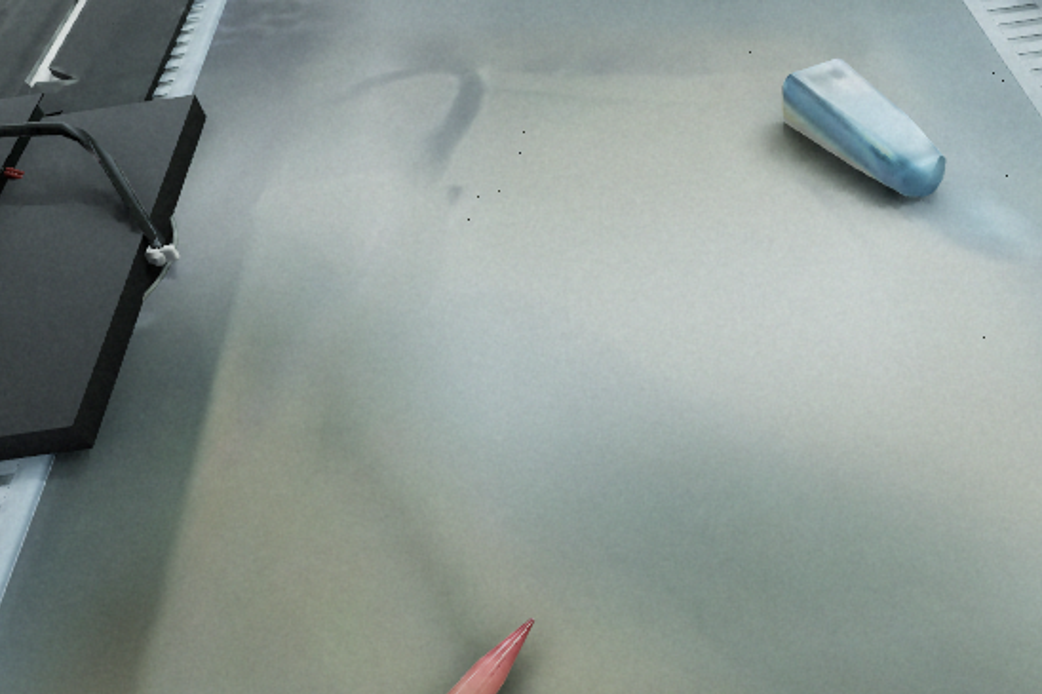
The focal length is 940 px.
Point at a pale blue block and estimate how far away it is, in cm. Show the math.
Pixel: (896, 145)
Edge pixels: (789, 74), (942, 177)
Apparent span = √((942 − 789)² + (177 − 74)²) = 184 px
Real span ≈ 6.7 cm
Distance from the camera = focal length × real span ÷ apparent span = 940 × 6.7 ÷ 184 = 34.2 cm
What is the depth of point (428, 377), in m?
0.288
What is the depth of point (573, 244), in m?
0.321
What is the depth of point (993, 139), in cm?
33.3
